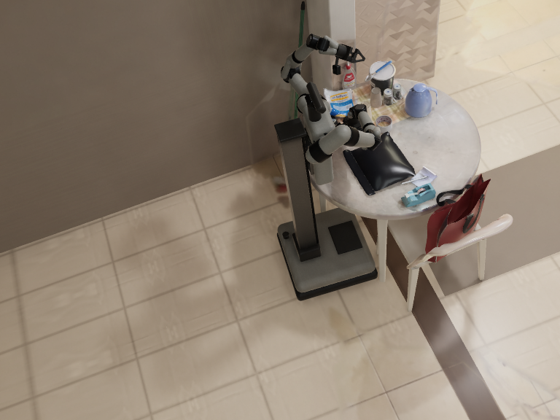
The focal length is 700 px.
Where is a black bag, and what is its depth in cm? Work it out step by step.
Location: (373, 169)
Opposite edges: (353, 174), (402, 152)
Size in pixels = √((402 - 353)² + (174 - 152)²) = 54 px
True size ≈ 27.7 cm
Distance from the camera = focal length · true size / size in pixels = 700 · 27.7 / 54 = 359.1 cm
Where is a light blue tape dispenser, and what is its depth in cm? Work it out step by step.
Location: (423, 197)
Opposite edges: (402, 201), (434, 189)
Size in pixels = √((434 - 402)² + (201 - 189)²) = 34 px
True size ≈ 16.6 cm
Distance from the camera = focal length · true size / size in pixels = 700 · 16.6 / 34 = 341.8 cm
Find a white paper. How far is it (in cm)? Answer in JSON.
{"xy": [426, 181], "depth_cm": 356.8}
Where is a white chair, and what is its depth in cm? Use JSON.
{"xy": [411, 237], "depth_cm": 377.2}
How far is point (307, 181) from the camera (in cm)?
352.3
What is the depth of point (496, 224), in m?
3.318
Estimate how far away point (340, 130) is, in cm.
309.1
